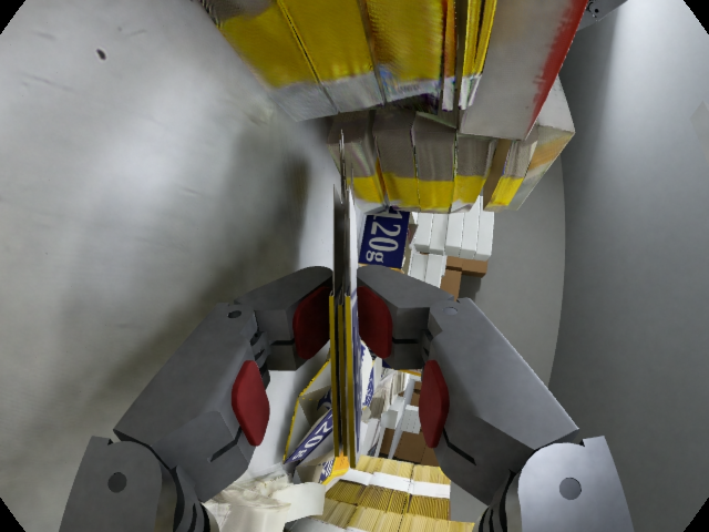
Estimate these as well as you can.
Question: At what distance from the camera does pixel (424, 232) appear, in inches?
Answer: 41.2 inches.

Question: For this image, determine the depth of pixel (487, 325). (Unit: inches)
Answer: 3.8 inches.

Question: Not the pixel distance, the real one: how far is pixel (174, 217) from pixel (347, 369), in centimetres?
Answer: 11.8 centimetres.

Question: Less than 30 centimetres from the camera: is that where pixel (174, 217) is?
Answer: Yes.

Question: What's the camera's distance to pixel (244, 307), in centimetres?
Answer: 11.3 centimetres.

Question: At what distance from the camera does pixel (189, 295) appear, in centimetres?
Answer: 15.2 centimetres.

